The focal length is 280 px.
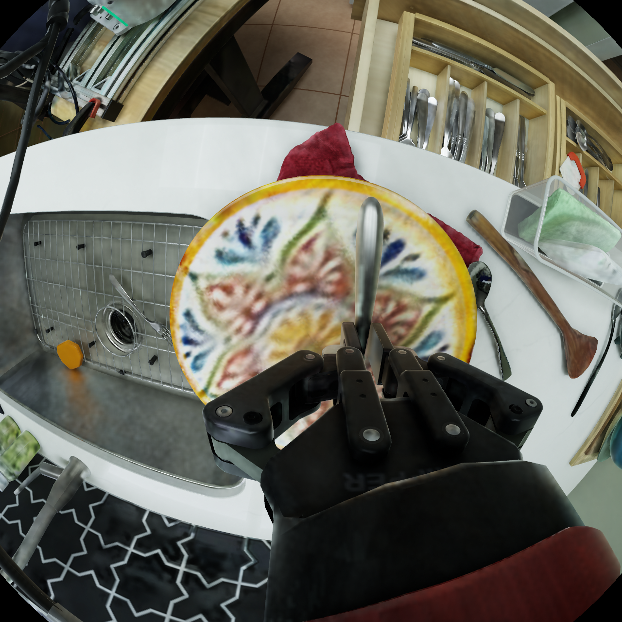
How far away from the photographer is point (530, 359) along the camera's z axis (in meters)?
0.27

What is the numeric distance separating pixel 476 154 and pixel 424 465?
1.430 feet

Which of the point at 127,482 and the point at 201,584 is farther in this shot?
the point at 127,482

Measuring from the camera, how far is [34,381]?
1.455ft

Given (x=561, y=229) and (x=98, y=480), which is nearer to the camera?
(x=561, y=229)

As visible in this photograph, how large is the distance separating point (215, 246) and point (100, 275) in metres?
0.49

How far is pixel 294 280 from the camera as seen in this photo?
0.22 metres

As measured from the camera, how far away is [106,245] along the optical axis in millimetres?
468

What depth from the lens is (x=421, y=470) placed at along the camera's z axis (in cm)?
6.4

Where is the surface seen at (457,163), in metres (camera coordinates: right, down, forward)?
(0.129, -0.129, 0.198)

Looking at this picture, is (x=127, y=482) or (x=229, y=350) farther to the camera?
(x=127, y=482)

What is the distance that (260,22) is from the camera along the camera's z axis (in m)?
0.75

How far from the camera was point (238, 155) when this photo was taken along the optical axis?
203 mm

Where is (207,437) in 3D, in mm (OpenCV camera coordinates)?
(-203, 248, 486)

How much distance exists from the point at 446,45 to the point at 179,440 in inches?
33.48

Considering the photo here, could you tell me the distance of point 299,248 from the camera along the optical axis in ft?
0.69

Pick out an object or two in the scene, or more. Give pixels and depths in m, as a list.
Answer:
- brown wooden spoon (575, 342): 0.246 m
- sink rack (148, 253): 0.460 m
- silver cutlery handle (365, 274): 0.151 m

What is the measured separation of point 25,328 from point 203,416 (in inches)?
34.16
